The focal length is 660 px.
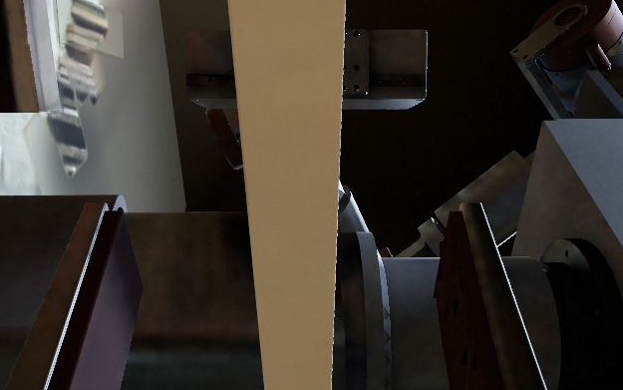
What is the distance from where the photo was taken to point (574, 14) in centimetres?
71.9

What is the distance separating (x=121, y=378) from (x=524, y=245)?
48.0cm

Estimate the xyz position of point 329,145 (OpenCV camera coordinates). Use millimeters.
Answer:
(3, -9, 124)

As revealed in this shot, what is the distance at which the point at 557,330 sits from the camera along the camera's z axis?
38.5 cm

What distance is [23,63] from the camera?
1.437ft

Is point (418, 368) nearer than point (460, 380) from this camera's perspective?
No

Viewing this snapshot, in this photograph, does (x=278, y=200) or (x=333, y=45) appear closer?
(x=333, y=45)

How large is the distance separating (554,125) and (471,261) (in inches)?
16.73

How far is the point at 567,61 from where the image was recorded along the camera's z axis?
707 millimetres

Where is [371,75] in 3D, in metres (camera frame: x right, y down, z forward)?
(0.037, -0.074, 0.411)

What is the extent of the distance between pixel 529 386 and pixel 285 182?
61 mm

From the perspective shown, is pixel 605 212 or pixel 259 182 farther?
pixel 605 212

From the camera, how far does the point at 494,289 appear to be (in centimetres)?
10.0

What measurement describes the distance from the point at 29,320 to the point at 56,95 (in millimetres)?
202

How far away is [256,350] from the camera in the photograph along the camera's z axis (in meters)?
0.350

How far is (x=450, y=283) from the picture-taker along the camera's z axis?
0.112 meters

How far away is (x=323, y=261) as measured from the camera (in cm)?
14.6

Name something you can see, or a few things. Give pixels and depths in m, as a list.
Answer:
- small light-brown board (304,139): 0.123 m
